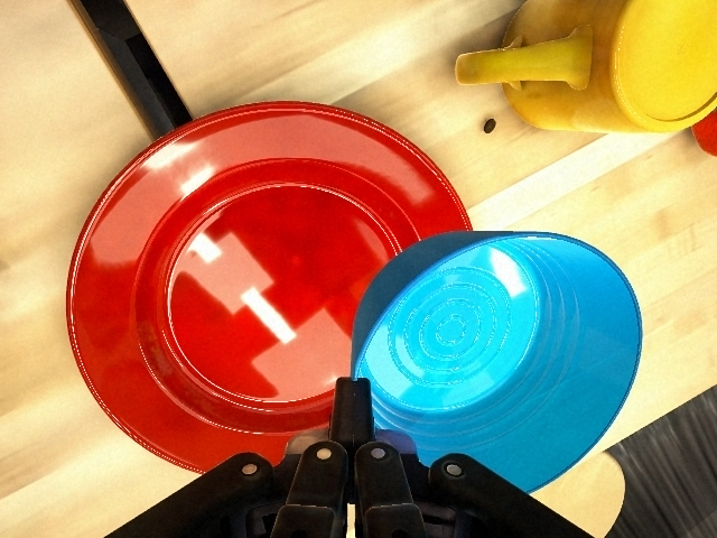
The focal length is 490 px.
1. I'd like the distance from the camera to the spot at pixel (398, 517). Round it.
The depth is 10 cm.
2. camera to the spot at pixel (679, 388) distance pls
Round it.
46 cm, roughly.
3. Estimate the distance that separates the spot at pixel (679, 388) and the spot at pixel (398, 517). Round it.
Best guess: 46 cm.
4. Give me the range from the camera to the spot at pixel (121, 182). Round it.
Close to 26 cm.
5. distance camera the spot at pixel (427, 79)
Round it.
It's roughly 31 cm from the lens.
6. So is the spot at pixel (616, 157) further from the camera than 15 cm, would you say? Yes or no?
Yes
